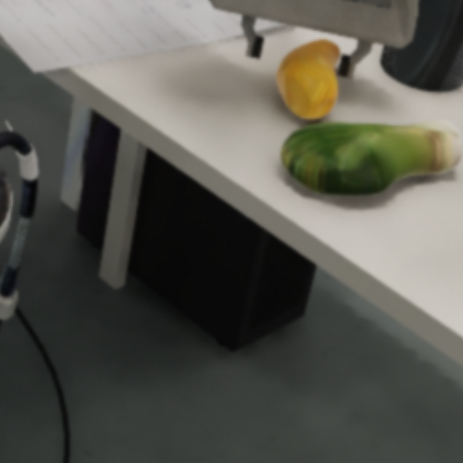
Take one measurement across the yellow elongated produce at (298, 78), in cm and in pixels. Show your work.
Real size ≈ 6.0 cm
Opposite edges: (276, 78), (336, 78)
Size in pixels = 336 − 276 = 60 px
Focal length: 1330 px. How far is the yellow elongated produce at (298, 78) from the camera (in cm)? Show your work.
Depth = focal length × real size / size in pixels = 1330 × 6.0 / 60 = 133.0 cm
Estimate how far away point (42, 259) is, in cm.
226.9
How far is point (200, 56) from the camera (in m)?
1.360
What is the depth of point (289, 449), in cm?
198.6
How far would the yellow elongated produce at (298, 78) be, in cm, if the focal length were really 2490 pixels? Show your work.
Depth = focal length × real size / size in pixels = 2490 × 6.0 / 60 = 249.0 cm
